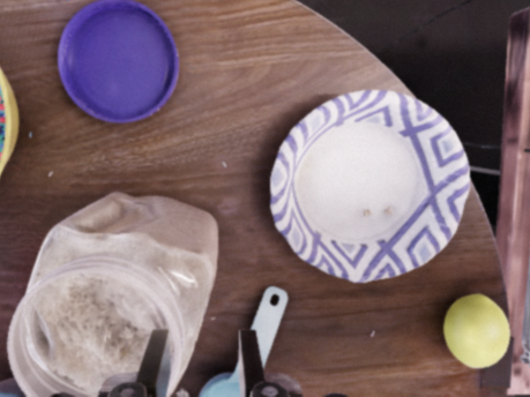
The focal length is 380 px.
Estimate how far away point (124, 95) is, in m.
0.315
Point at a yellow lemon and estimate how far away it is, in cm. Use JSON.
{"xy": [476, 321], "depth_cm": 30.4}
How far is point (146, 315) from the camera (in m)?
0.218
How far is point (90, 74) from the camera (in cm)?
31.3
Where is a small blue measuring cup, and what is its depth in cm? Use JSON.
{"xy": [265, 335], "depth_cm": 33.1}
